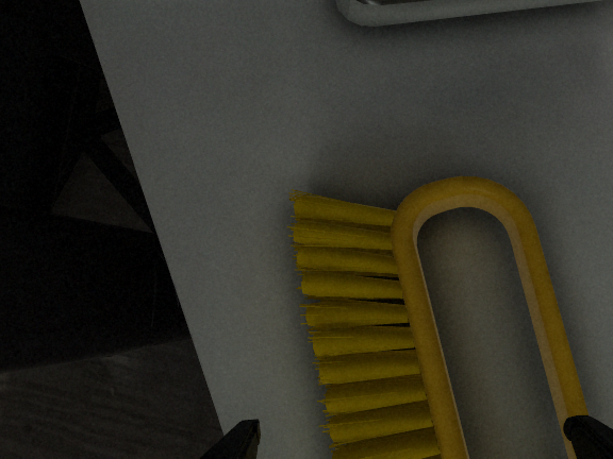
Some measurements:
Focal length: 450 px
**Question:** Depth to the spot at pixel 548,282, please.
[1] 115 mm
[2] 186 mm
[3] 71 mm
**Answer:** 1

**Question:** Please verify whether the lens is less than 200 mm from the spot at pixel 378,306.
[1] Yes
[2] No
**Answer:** 1

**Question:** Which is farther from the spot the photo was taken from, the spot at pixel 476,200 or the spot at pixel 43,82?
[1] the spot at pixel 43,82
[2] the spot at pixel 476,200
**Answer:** 1

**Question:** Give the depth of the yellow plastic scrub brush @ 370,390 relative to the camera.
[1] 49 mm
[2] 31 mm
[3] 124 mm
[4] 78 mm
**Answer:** 3

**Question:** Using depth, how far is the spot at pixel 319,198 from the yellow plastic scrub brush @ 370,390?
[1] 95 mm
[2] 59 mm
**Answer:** 2

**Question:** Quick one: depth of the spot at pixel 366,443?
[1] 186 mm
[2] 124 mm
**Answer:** 2

